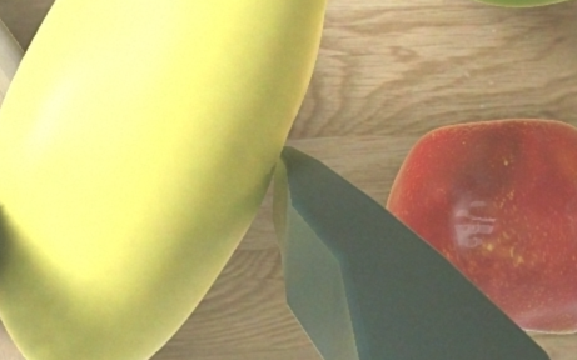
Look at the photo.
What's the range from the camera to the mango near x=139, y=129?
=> 128 mm.
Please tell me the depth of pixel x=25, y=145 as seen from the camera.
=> 130 mm.
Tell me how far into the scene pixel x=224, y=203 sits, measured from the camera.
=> 140 mm.
